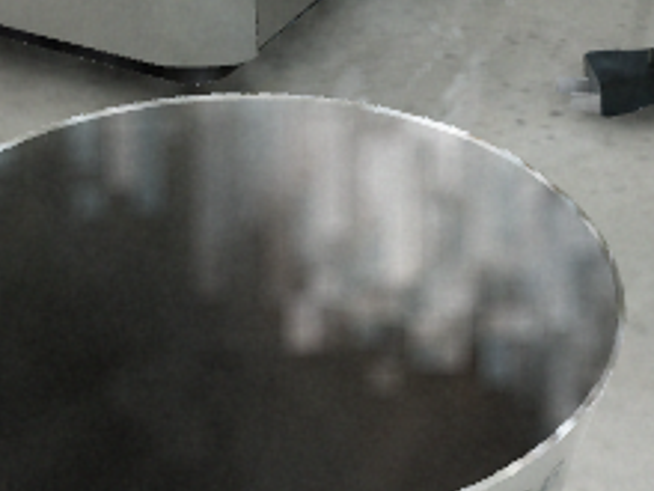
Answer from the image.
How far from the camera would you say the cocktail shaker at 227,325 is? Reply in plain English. Roughly 0.225m from the viewpoint.
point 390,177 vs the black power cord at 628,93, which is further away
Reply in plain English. The black power cord at 628,93 is the farther one.
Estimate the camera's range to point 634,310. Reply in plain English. About 0.449m.
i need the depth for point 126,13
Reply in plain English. Roughly 0.527m from the viewpoint.
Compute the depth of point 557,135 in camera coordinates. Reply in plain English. That's 0.528m.
